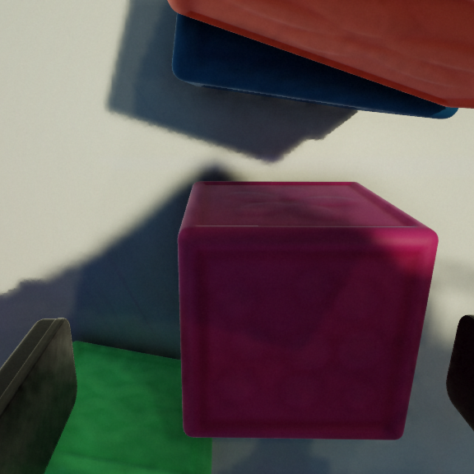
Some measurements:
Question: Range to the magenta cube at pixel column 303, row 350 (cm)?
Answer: 9.4

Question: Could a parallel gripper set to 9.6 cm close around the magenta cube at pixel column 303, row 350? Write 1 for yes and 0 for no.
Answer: 1

